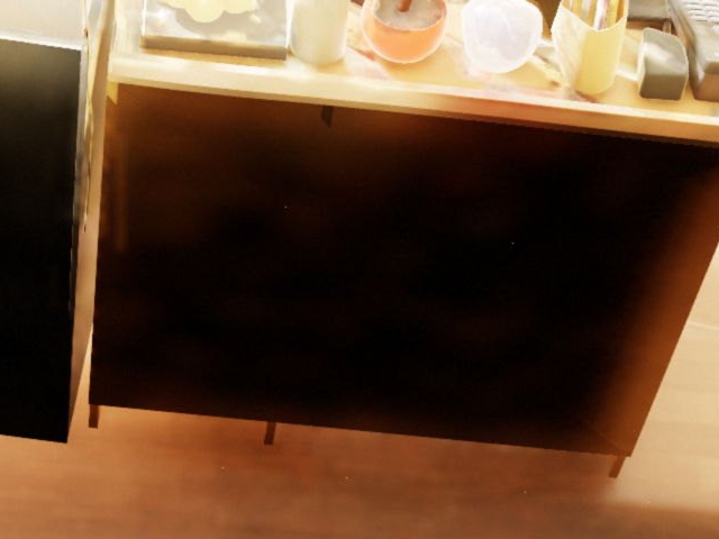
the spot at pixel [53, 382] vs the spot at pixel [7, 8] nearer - The spot at pixel [7, 8]
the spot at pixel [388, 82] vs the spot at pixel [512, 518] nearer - The spot at pixel [388, 82]
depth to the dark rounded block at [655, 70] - 2.61 meters
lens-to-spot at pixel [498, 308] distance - 2.87 meters
